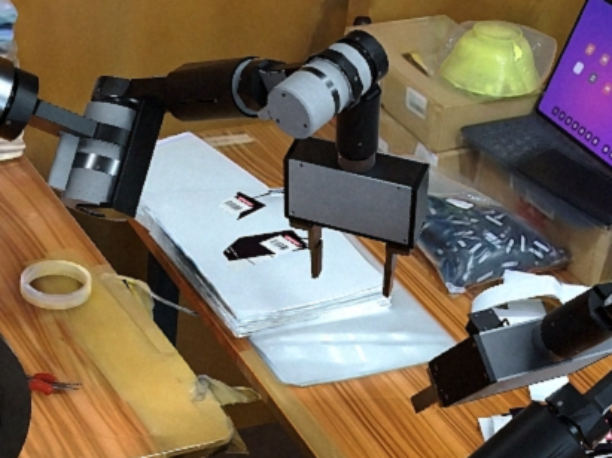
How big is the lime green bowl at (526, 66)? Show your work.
True size ≈ 15.3 cm
Opposite edges: (441, 45), (549, 72)
Size in pixels = √((549 - 441)² + (72 - 45)²) = 111 px
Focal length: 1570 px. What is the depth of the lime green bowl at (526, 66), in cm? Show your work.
Depth = focal length · true size / size in pixels = 1570 · 15.3 / 111 = 216.4 cm
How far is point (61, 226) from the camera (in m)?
2.05
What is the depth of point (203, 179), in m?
2.16
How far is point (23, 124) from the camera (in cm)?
166.0
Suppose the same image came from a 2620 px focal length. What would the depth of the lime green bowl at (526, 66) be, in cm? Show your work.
Depth = focal length · true size / size in pixels = 2620 · 15.3 / 111 = 361.1 cm
